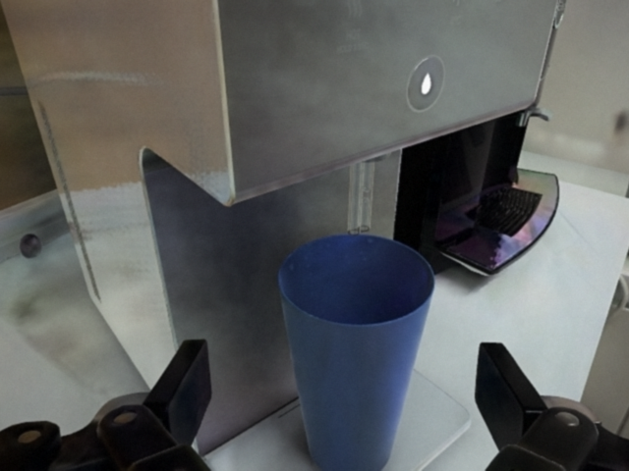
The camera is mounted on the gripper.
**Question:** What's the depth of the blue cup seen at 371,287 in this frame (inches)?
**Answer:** Around 13.0 in.

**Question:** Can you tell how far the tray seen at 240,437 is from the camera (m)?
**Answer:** 0.362 m.

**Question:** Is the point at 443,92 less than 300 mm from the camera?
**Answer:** Yes.

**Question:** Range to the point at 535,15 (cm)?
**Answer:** 22.5 cm from the camera.

